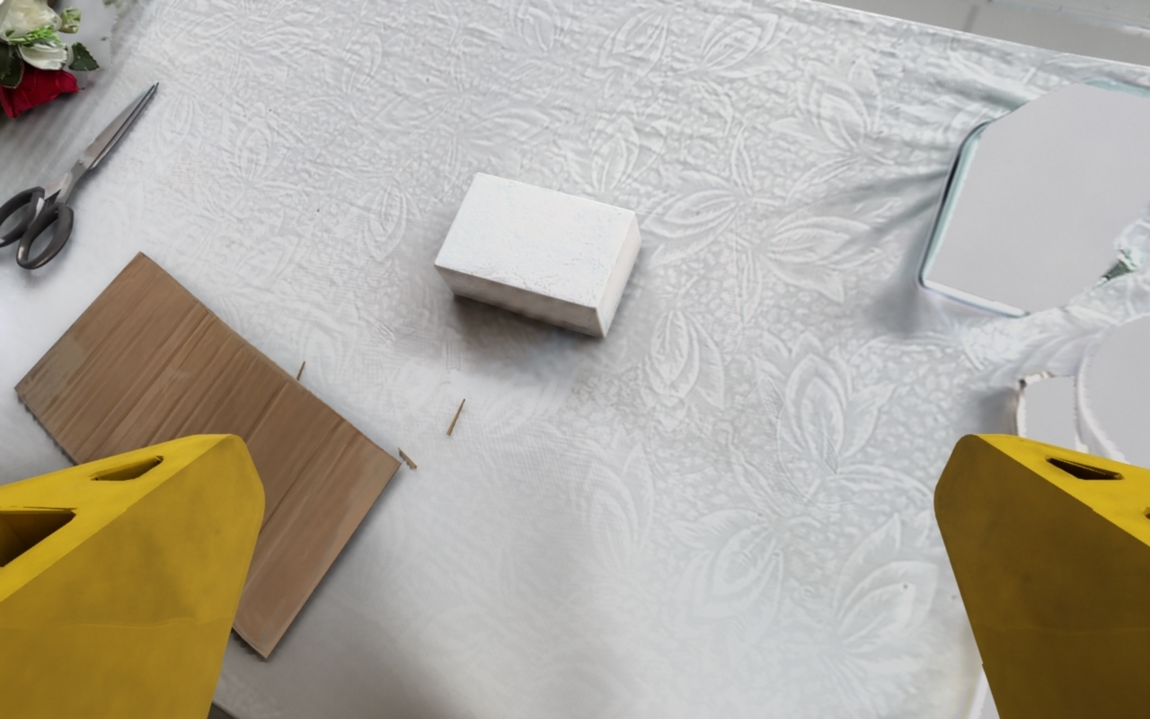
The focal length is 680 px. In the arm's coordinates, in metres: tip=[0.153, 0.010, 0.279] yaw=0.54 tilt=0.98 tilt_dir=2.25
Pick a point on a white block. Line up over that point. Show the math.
White block: pixel (551, 232)
Spot straight below the gripper: (689, 545)
Error right in the picture ≈ -0.065 m
Error up in the picture ≈ 0.162 m
Picture right, in the arm's axes = (cos(yaw), sin(yaw)) = (cos(0.54), sin(0.54)) = (0.858, 0.514)
Picture up, in the arm's axes = (-sin(yaw), cos(yaw)) = (-0.514, 0.858)
Move = error right × picture right + error up × picture up = -0.065 × (0.858, 0.514) + 0.162 × (-0.514, 0.858) = (-0.139, 0.106) m
Target = tip + move = (0.153, 0.010) + (-0.139, 0.106) = (0.014, 0.116) m
Length of the move = √((-0.139)² + 0.106²) = 0.175 m
Lined up already (within 0.02 m)? 0.175 ≥ 0.02, so no
